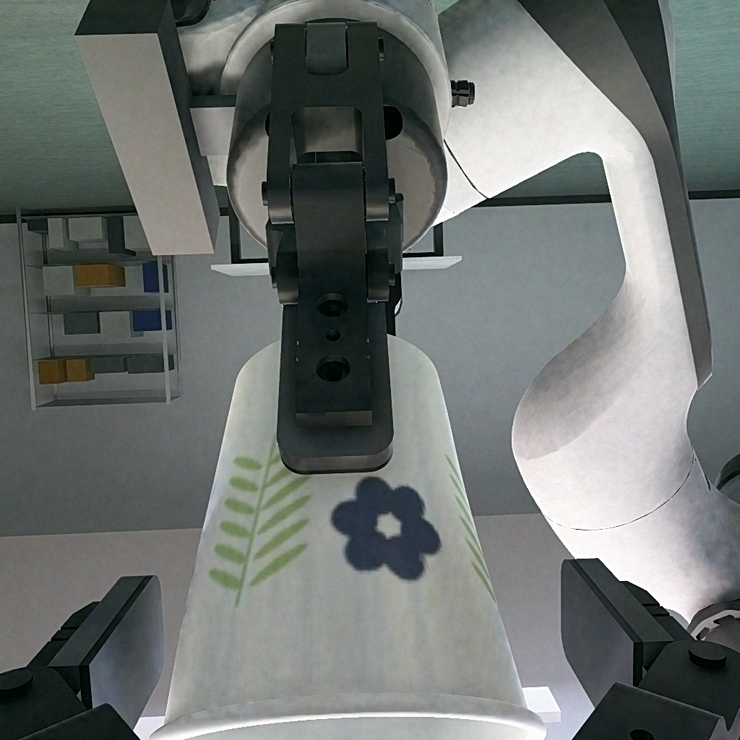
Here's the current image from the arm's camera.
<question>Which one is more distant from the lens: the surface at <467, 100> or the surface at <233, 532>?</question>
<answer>The surface at <467, 100> is further.</answer>
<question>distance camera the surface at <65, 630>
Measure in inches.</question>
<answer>Approximately 4.9 in.</answer>
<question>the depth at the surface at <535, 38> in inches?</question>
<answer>Looks like 11.8 in.</answer>
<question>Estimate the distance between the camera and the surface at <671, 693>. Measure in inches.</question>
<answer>3.6 in from the camera.</answer>
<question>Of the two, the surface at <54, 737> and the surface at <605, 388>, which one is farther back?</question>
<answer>The farther one is the surface at <605, 388>.</answer>
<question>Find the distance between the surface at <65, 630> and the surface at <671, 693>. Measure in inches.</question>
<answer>Straight line: 4.0 in.</answer>
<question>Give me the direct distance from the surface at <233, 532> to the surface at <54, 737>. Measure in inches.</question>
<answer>2.1 in</answer>
